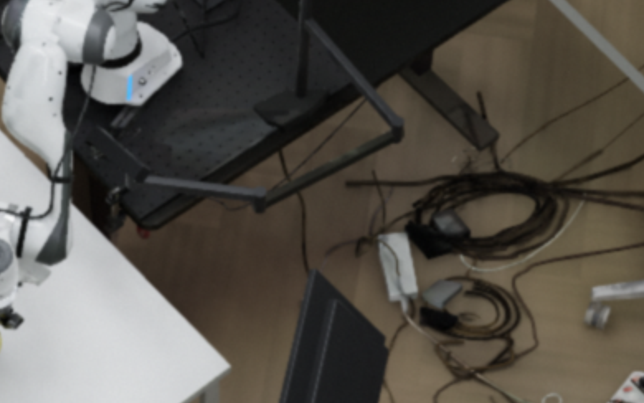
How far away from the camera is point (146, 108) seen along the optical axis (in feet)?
15.255

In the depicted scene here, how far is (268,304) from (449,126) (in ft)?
2.394

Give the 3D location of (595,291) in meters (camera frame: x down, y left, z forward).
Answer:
(0.219, -0.665, 5.215)

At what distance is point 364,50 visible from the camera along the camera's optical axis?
4.796 metres

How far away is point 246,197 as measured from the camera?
4.216m

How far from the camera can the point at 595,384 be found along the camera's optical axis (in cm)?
520.2

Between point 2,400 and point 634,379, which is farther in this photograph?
point 634,379

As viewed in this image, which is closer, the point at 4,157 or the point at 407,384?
the point at 4,157

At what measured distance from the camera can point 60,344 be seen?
14.368ft

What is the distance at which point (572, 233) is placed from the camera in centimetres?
544.6

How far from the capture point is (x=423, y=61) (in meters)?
5.622

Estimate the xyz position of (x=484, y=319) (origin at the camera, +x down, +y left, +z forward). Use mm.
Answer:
(292, -402, 5293)

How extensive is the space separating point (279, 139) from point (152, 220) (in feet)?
1.131

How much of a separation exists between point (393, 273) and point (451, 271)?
6.09 inches

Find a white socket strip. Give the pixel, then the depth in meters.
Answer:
[397,288], 5.294 meters

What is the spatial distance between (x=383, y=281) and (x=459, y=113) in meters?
0.544

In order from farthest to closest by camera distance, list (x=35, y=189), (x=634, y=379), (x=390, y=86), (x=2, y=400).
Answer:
(x=390, y=86) > (x=634, y=379) > (x=35, y=189) > (x=2, y=400)

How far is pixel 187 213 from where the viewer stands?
543.6 centimetres
